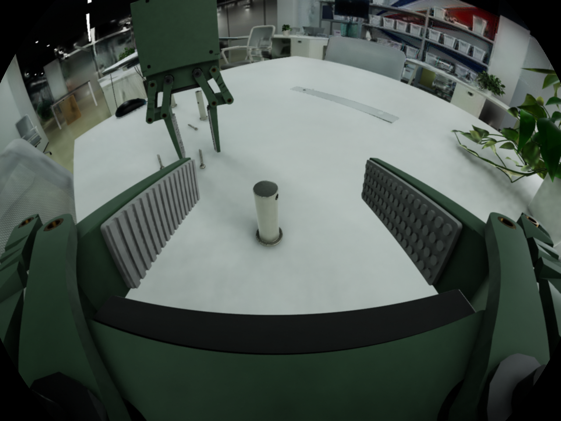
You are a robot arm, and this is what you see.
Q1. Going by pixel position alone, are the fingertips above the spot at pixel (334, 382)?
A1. yes

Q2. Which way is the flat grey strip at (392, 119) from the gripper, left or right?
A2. right

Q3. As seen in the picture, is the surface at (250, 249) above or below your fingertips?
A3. below

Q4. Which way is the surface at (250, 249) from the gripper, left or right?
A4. left

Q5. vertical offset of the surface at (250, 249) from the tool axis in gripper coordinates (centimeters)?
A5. 9.2 centimeters down

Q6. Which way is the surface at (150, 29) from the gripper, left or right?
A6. left

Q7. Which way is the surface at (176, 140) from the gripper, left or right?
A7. left

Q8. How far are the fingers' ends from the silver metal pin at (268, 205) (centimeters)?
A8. around 5.0 centimeters

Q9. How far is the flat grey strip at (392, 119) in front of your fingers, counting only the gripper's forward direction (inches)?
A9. around 13.5 inches

